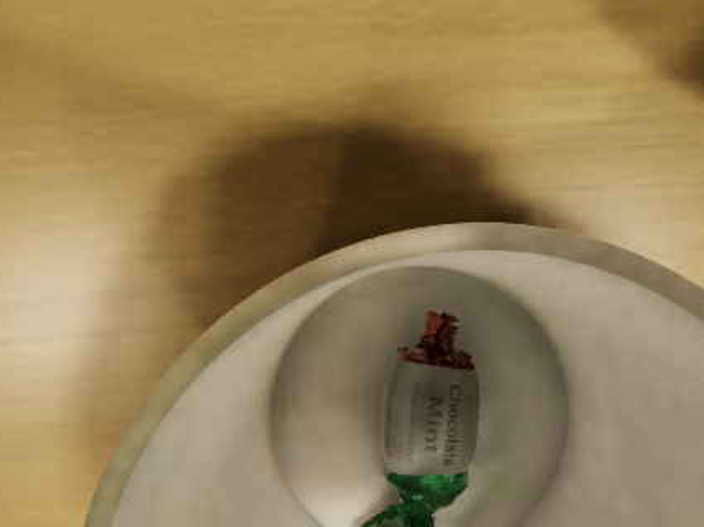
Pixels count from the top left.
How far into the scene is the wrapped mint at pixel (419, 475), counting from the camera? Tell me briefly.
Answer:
It's roughly 197 millimeters from the lens.
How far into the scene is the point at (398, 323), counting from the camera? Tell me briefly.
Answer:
It's roughly 209 millimeters from the lens.
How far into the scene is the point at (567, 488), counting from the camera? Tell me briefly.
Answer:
It's roughly 203 millimeters from the lens.
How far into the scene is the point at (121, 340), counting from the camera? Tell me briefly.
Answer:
It's roughly 217 millimeters from the lens.
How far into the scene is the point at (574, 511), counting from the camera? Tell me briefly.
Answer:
It's roughly 196 millimeters from the lens.
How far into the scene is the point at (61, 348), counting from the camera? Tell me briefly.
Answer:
It's roughly 217 millimeters from the lens.
